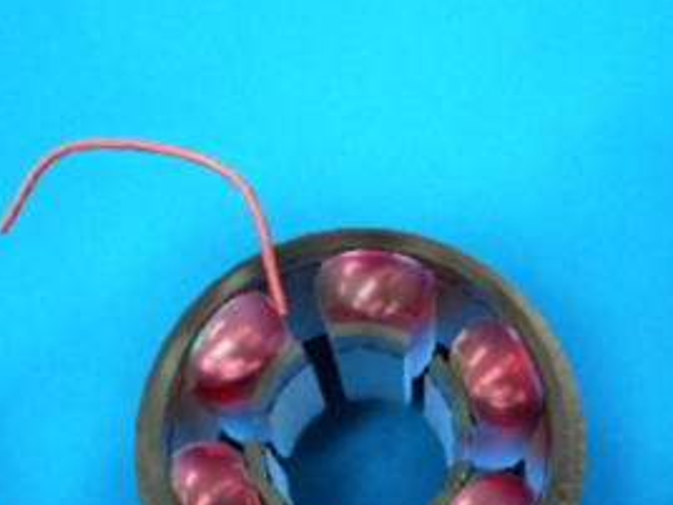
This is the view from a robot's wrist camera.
The straight-line distance between the red wound stator at (x=247, y=337) and the spot at pixel (x=619, y=252) is 4.5 centimetres.
The distance of the spot at pixel (x=292, y=358) from the spot at pixel (x=234, y=280) is about 0.8 centimetres.
Of the spot at pixel (x=8, y=192) and the spot at pixel (x=292, y=358), the one farther from the camera is the spot at pixel (x=8, y=192).
Checking the spot at pixel (x=619, y=252) against the spot at pixel (x=234, y=280), the one with less depth is the spot at pixel (x=234, y=280).
As the crow flies, the spot at pixel (x=76, y=440) to the spot at pixel (x=8, y=192) is 2.7 centimetres.
